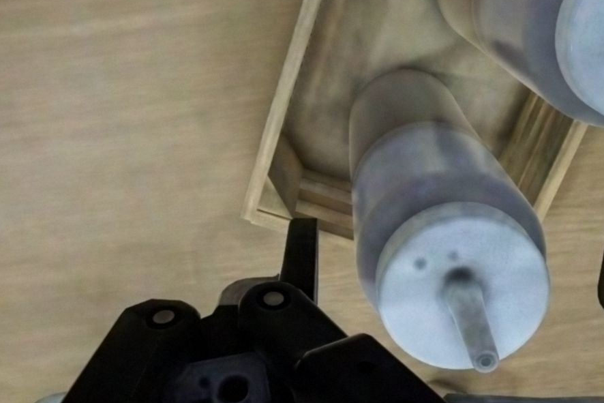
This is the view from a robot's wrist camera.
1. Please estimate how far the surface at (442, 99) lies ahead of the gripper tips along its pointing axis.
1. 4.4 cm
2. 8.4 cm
2
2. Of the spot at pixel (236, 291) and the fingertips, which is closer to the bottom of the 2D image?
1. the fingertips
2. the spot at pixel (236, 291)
2
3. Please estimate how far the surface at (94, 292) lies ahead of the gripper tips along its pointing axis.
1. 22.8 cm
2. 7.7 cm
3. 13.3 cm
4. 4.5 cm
3
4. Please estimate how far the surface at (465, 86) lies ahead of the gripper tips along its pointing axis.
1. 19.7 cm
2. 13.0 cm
2
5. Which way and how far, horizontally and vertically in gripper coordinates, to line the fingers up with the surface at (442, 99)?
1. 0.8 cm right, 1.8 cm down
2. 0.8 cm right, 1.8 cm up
2
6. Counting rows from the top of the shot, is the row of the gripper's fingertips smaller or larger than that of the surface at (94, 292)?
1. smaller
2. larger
1
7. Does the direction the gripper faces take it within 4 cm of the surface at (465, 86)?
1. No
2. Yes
2
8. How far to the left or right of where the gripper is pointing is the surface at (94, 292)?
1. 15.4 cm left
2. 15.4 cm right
1
